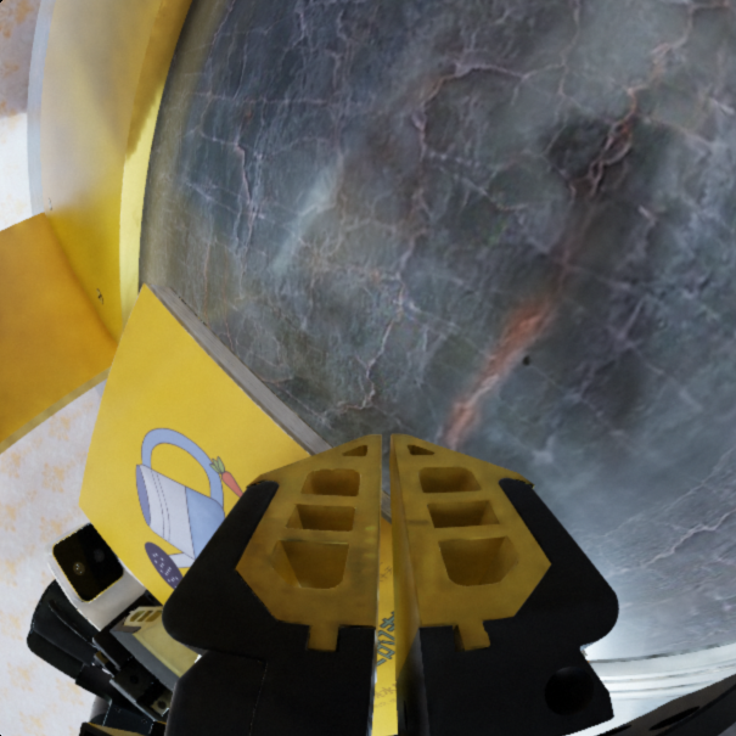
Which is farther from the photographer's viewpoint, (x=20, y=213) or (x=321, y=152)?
(x=20, y=213)

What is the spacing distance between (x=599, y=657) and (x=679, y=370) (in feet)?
0.593

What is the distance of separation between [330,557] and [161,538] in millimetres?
118

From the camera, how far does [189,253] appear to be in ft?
0.427

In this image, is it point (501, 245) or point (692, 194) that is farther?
point (501, 245)

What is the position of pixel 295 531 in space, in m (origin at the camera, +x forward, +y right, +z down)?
(0.051, -0.011, 0.025)

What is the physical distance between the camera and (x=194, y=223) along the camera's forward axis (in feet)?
0.390

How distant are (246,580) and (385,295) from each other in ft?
0.236

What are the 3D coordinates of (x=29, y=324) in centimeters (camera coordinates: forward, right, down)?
(17.8, -24.6, -3.2)

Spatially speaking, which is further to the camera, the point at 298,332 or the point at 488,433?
the point at 298,332

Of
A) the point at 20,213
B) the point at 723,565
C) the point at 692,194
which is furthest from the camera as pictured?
the point at 20,213

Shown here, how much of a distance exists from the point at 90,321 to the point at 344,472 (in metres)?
0.247

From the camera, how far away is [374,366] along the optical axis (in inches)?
4.14

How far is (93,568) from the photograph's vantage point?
0.495ft

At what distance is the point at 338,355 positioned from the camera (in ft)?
0.364

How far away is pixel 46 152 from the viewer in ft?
0.531

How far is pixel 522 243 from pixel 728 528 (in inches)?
4.09

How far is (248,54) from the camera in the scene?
0.232 ft

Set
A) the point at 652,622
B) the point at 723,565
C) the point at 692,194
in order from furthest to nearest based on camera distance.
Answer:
the point at 652,622, the point at 723,565, the point at 692,194

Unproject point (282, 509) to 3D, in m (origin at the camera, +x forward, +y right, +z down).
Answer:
(0.057, -0.014, 0.024)

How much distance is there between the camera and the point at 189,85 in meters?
0.086

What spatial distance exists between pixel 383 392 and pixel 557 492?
61mm

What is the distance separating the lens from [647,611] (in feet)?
0.293
